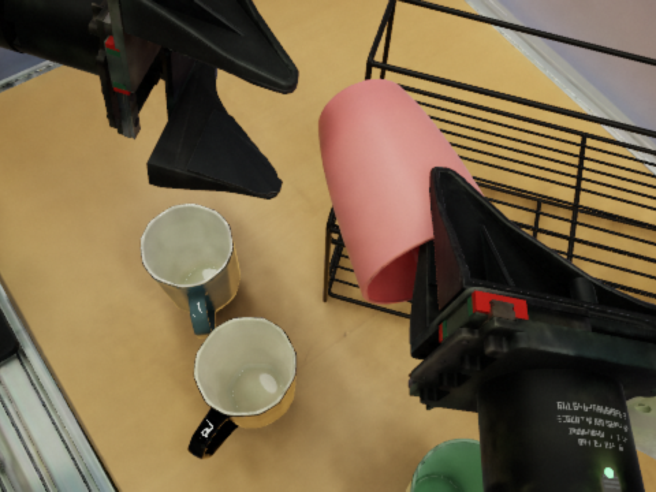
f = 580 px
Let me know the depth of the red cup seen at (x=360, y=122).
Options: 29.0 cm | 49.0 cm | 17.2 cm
29.0 cm
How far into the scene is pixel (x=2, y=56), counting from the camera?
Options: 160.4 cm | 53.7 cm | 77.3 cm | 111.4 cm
77.3 cm
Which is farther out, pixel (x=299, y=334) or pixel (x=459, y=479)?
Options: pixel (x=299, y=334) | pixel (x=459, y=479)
pixel (x=299, y=334)
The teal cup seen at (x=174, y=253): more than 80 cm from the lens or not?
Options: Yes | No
No
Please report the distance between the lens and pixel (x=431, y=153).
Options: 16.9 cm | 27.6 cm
27.6 cm
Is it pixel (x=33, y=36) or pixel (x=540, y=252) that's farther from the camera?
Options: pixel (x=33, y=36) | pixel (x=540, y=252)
pixel (x=33, y=36)
